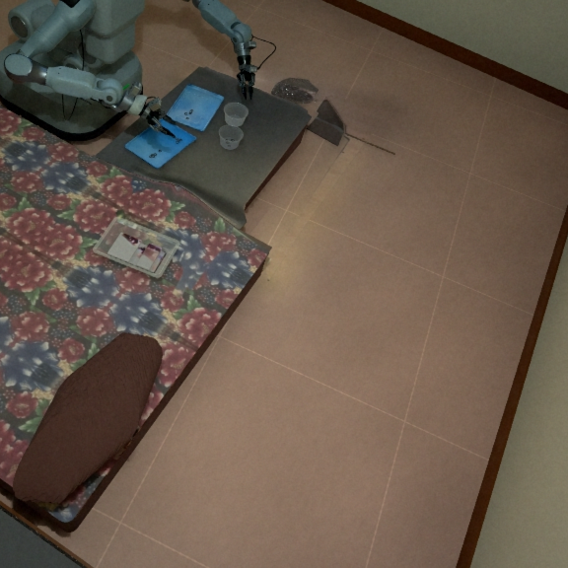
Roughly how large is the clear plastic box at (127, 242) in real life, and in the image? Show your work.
Real size ~ 28.8 cm
Edges: (103, 233), (170, 260)
Apparent size = sqrt((170 - 103)**2 + (260 - 233)**2) = 72 px
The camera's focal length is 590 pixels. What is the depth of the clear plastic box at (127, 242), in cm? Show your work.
Depth = focal length * real size / apparent size = 590 * 28.8 / 72 = 236.0 cm
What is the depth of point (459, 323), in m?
2.586
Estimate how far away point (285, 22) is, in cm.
379.1
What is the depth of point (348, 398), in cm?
229.5
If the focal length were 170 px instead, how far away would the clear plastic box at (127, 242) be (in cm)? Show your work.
Depth = focal length * real size / apparent size = 170 * 28.8 / 72 = 68.0 cm
